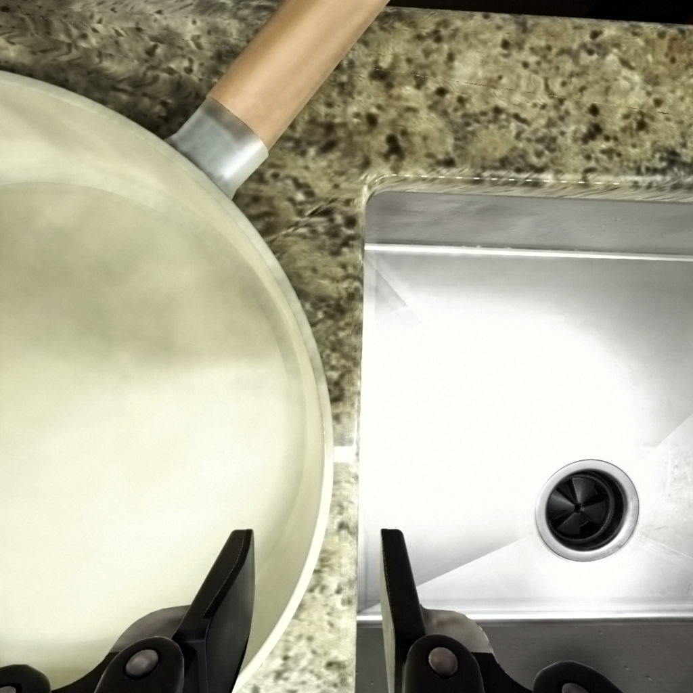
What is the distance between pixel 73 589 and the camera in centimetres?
19.1

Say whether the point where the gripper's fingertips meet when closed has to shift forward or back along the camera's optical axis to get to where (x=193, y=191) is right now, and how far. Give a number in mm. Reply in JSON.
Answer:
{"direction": "forward", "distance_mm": 41}

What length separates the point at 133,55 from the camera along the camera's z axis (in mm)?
179

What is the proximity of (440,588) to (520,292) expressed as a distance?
1.040ft

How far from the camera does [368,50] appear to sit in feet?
0.602

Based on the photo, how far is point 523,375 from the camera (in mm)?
362

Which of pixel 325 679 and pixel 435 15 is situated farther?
pixel 325 679

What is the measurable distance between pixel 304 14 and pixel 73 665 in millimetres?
328

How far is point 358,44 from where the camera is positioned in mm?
183

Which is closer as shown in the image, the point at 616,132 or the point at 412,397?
the point at 616,132

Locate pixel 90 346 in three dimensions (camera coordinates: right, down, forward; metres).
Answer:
(-0.132, 0.000, 0.183)

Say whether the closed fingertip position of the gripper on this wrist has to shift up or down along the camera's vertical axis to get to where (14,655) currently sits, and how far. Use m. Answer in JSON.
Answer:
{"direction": "down", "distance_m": 0.101}

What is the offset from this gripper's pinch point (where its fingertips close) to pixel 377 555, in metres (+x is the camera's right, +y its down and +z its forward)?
(0.041, 0.152, 0.259)

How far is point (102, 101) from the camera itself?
180 mm

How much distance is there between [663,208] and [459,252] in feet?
0.500

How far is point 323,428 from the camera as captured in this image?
0.457 feet

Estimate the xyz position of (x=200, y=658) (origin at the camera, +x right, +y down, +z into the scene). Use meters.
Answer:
(-0.028, 0.059, 0.067)

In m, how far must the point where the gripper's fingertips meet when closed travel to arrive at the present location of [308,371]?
0.070

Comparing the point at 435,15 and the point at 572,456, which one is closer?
the point at 435,15

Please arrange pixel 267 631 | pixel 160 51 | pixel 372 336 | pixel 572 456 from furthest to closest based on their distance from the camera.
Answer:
pixel 572 456
pixel 372 336
pixel 160 51
pixel 267 631

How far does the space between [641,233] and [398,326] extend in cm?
20.8

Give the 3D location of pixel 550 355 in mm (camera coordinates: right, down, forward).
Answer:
(208, 9, 361)

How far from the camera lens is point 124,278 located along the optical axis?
0.181 meters

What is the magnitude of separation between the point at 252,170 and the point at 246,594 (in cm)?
14.7

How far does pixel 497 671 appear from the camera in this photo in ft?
0.205

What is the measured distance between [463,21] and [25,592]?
0.381 metres

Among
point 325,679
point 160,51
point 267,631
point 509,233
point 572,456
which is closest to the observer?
point 267,631
